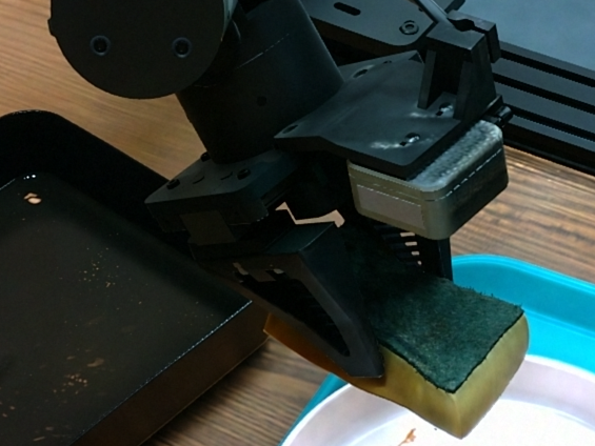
**Question:** depth from camera for point <571, 147>
I need it in mm.
**Answer:** Approximately 979 mm.

**Question:** Estimate how far from the lens point <244, 23> is. I need it in mm.
**Answer:** I'd estimate 693 mm.

**Question:** Which is further into the scene, point <379, 105> or point <521, 412>?
**Answer:** My answer is point <521, 412>.

**Question:** How far apart, point to point, are point <379, 105> and point <166, 418>, in mm?
**Answer:** 241 mm or so.

